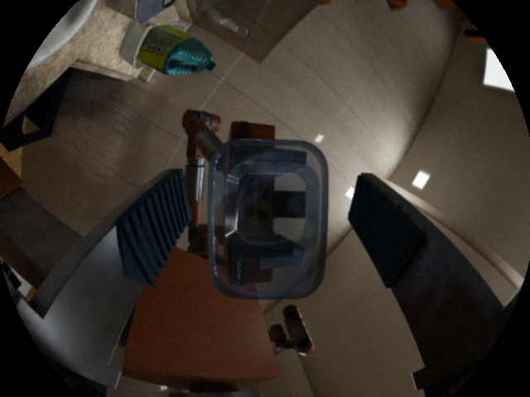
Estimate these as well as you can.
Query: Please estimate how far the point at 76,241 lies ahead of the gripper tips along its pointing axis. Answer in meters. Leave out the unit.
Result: 0.08
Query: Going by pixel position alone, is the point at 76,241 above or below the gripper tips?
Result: below
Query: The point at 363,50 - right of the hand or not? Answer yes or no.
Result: yes
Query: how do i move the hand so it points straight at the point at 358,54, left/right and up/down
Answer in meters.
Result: 0.20 right, then 0.18 up
